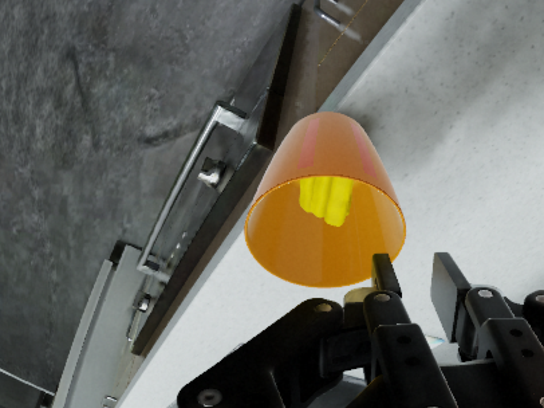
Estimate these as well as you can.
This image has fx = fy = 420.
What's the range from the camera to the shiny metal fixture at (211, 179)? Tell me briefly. It's 521 millimeters away.
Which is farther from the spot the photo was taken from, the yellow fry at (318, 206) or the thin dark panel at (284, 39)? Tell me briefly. I'd go with the thin dark panel.
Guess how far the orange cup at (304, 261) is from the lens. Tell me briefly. That's 233 millimeters.
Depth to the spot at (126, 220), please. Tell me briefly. It's about 1627 millimeters away.
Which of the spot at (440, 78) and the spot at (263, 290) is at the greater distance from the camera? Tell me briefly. The spot at (263, 290) is the farther one.
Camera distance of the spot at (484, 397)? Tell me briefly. Around 76 millimeters.
